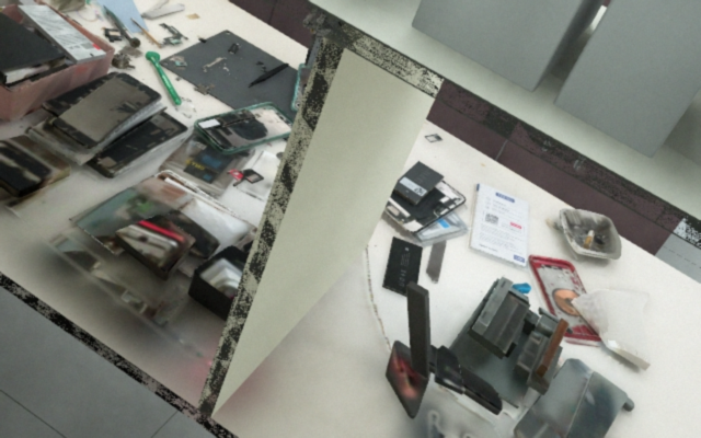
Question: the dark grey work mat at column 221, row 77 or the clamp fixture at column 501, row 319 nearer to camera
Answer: The clamp fixture

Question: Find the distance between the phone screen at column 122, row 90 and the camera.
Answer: 43.6 inches

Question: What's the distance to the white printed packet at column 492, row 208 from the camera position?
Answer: 48.3 inches

